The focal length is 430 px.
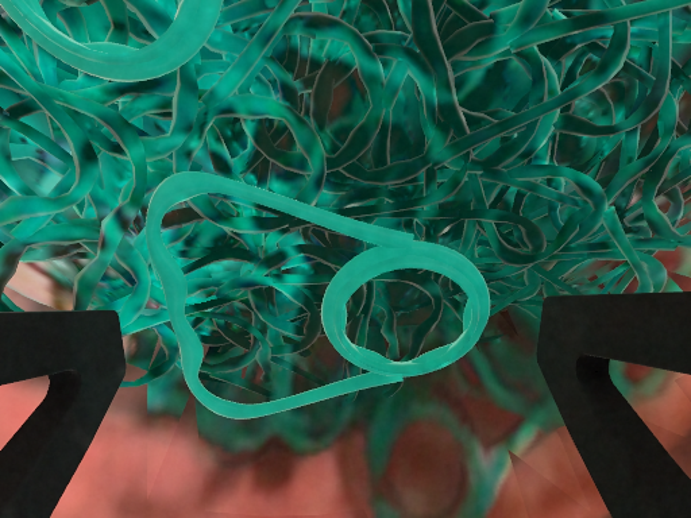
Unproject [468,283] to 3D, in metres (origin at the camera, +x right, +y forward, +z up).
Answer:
(0.023, 0.079, -0.005)

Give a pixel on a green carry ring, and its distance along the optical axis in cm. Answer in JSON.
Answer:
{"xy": [174, 189], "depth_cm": 7.1}

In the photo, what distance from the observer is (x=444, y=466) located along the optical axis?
0.450 feet

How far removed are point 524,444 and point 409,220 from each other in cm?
8.3

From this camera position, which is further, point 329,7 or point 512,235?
point 512,235

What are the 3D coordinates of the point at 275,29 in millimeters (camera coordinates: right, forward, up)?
(-13, 79, 42)

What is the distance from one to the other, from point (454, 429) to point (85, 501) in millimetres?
110

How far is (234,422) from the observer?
0.133 meters

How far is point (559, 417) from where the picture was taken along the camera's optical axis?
0.146m

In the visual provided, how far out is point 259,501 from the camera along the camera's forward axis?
4.85 inches

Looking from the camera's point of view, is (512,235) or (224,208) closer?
(224,208)

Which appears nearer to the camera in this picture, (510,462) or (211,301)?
(211,301)

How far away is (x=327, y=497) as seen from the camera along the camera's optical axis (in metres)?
0.125

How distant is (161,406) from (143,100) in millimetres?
89

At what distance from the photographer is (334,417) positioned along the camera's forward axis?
0.448 ft

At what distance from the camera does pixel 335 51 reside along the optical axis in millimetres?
93

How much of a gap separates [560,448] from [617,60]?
116 mm

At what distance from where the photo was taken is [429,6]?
8.1cm
